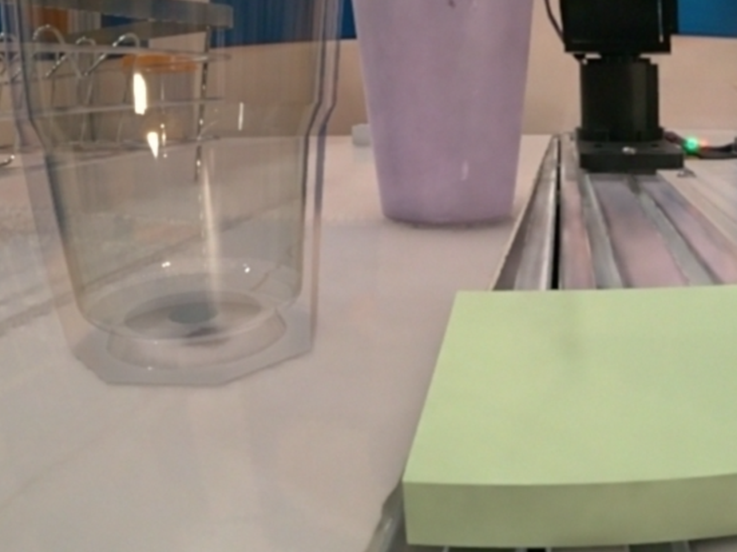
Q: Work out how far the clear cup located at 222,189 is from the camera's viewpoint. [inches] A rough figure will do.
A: 5 inches.
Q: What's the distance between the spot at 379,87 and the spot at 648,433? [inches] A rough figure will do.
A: 8 inches.
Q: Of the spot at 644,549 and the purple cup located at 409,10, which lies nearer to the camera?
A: The spot at 644,549.
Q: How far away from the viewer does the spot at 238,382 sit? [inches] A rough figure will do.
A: 5 inches.
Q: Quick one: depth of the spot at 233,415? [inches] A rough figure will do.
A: 5 inches.
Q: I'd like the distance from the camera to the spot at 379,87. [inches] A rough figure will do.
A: 10 inches.
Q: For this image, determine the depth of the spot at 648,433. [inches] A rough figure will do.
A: 3 inches.
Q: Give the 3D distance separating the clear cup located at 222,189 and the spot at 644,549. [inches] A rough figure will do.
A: 4 inches.
